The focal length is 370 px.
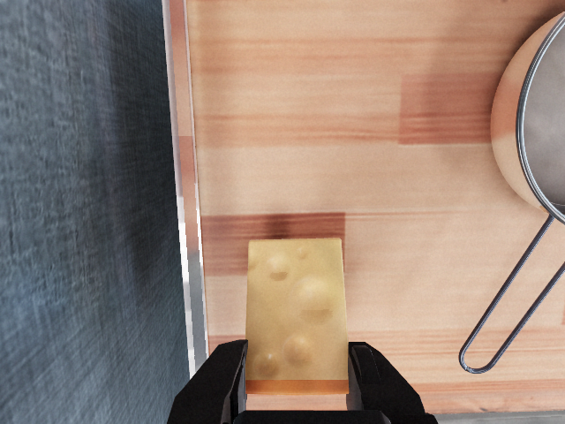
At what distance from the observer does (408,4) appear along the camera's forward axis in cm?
15.3

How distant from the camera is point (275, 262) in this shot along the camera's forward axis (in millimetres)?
146

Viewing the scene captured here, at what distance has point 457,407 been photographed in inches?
7.60

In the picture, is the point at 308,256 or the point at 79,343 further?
the point at 79,343

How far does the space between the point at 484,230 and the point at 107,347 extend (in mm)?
211

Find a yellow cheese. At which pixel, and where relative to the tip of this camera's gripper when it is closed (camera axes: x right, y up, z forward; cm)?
(289, 286), offset (-0.3, 3.0, 0.7)

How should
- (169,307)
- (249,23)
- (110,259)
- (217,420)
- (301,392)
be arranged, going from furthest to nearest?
(169,307)
(110,259)
(249,23)
(301,392)
(217,420)

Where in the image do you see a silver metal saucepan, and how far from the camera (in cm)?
[538,86], 15.9 cm

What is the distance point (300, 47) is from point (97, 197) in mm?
135

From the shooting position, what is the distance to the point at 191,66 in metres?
0.157

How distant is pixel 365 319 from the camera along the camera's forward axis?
182 mm

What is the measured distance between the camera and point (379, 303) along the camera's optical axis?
0.592ft

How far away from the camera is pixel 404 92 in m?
0.160

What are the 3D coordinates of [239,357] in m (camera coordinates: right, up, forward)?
(-0.014, -0.048, 0.120)

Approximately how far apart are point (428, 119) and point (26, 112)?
16.9cm

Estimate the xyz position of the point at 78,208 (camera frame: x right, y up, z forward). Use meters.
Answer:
(-0.103, 0.002, 0.184)

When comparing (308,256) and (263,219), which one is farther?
(263,219)

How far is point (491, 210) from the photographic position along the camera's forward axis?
0.561 feet

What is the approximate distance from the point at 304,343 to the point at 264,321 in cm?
1.7
